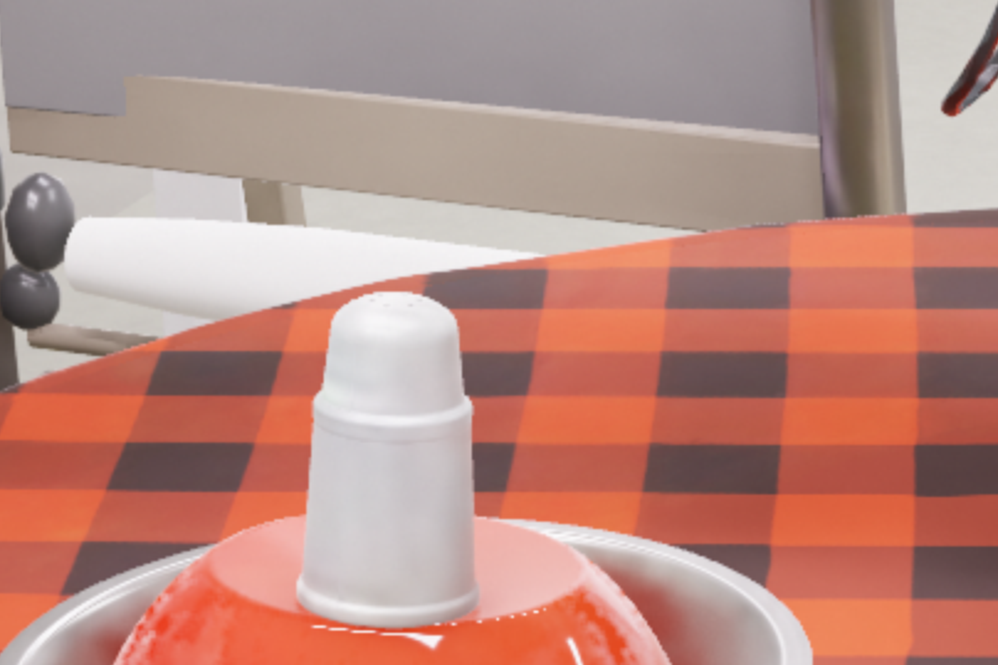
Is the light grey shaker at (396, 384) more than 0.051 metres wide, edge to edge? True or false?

false

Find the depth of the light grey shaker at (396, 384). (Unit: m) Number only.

1.3

